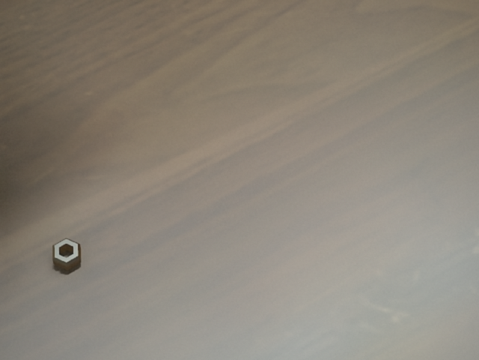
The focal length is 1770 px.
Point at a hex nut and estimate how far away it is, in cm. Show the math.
Location: (66, 265)
Opposite edges: (66, 237), (66, 269)
Size in pixels = 269 - 237 = 32 px
Physical size ≈ 1.0 cm
Distance = focal length * physical size / size in pixels = 1770 * 1.0 / 32 = 55.3 cm
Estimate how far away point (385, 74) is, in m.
0.59
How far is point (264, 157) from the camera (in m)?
0.58
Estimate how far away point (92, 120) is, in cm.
58.4
